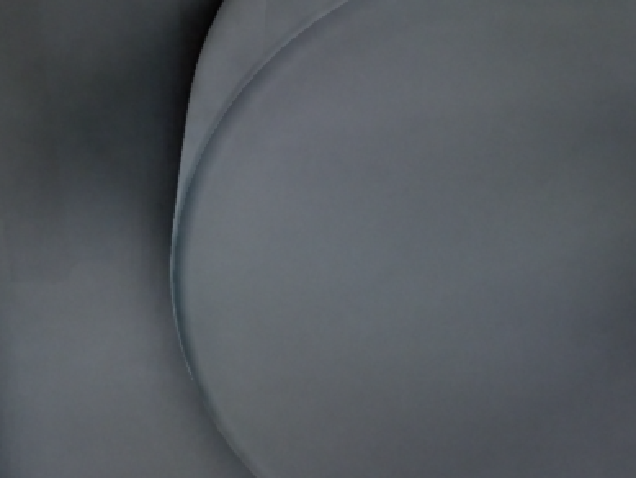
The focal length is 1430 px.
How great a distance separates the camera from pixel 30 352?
0.094m

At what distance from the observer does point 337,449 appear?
74mm

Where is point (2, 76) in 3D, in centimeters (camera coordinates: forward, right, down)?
(8.6, -1.8, -0.9)

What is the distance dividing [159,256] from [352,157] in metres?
0.026

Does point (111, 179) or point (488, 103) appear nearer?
point (488, 103)

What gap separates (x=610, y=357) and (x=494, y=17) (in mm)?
19

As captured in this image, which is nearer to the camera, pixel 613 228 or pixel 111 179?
pixel 613 228

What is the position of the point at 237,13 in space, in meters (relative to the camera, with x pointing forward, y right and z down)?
(0.076, -0.004, -0.012)

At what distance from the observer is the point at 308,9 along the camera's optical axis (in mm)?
66

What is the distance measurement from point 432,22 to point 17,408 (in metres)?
0.045

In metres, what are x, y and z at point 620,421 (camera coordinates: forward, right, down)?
(0.072, 0.015, 0.009)

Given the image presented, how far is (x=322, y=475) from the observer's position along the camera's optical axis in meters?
0.075

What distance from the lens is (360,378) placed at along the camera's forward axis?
2.85 inches

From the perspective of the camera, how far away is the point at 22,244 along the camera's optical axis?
91 mm

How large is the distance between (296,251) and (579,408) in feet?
0.055

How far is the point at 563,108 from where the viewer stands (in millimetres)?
65

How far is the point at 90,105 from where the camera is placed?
8.6 cm

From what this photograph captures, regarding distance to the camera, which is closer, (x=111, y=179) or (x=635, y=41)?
(x=635, y=41)

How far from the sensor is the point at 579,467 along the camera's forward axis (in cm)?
7.4
